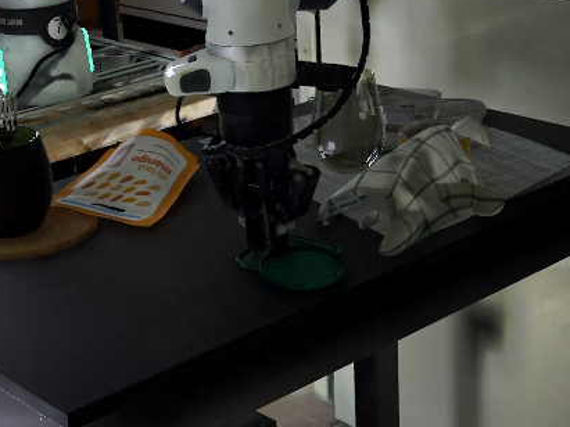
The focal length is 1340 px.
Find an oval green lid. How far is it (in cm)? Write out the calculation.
Pixel: (315, 269)
Endpoints: (259, 267), (343, 267)
Span in pixels = 343 - 259 = 84 px
Physical span ≈ 8.6 cm
Distance from the camera = focal length * physical span / span in pixels = 1340 * 8.6 / 84 = 137.2 cm
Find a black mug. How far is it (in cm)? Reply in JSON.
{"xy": [22, 196], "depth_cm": 146.5}
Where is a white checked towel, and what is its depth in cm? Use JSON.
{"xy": [419, 172], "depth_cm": 143.7}
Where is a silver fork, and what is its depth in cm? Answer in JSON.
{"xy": [0, 140], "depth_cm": 144.7}
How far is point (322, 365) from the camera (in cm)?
134.8
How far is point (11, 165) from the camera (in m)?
1.456
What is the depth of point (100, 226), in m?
1.538
